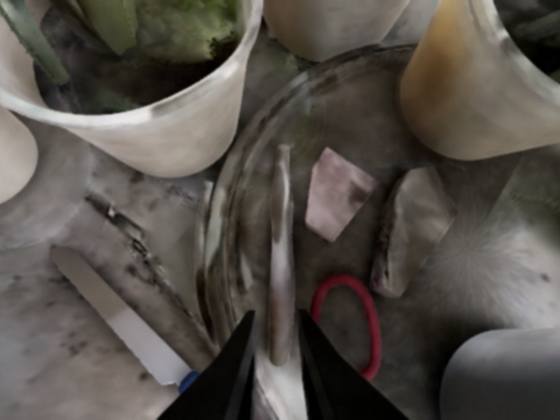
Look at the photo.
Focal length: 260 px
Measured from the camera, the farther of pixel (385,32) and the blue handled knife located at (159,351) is pixel (385,32).
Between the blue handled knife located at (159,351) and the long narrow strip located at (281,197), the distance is 103 millimeters.
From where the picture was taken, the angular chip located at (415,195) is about 139 millimeters away.
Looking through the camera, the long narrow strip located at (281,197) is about 138 millimeters away.
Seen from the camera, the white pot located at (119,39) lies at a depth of 112 millimeters.
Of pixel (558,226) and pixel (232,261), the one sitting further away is pixel (558,226).
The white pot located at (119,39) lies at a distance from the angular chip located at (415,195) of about 159 millimeters.
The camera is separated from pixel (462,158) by 155 millimeters.
